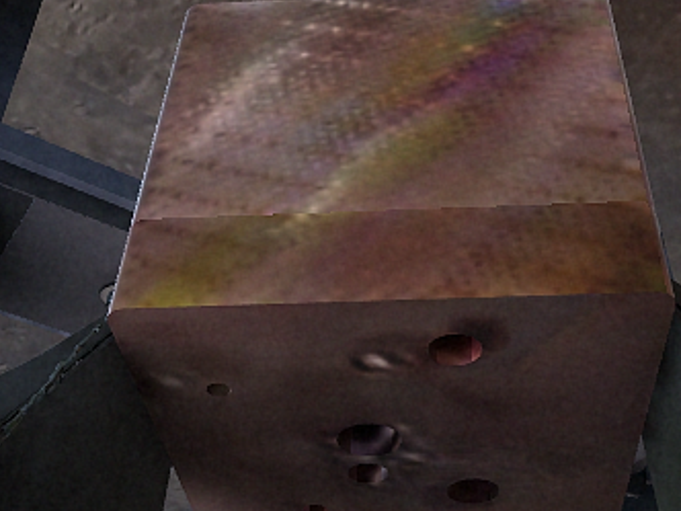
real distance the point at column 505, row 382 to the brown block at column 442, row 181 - 0.026 m.
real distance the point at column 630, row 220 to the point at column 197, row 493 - 0.076 m.
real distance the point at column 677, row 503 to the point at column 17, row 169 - 0.298 m.
